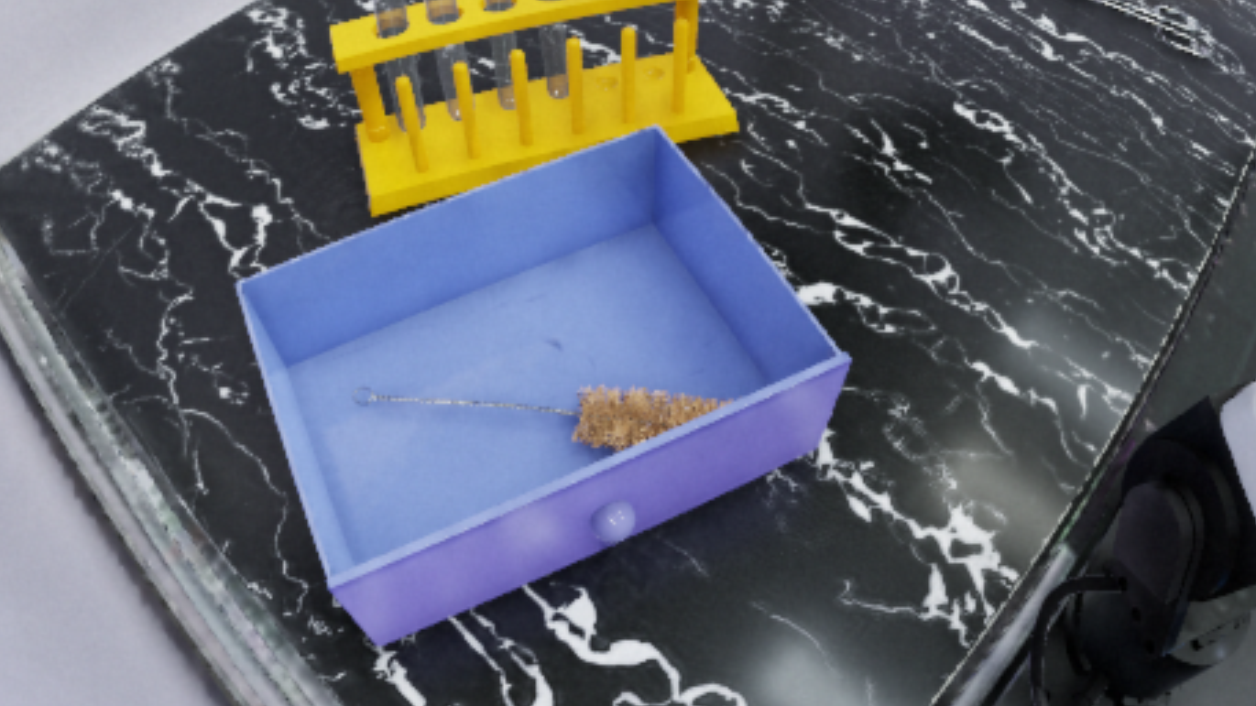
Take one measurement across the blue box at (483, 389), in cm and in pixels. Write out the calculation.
Actual size ≈ 23.5 cm
Opposite edges: (291, 472), (774, 265)
Size in pixels = √((774 - 291)² + (472 - 265)²) = 525 px
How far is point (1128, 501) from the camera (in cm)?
25.7
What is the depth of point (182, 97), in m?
0.600
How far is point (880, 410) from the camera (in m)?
0.419
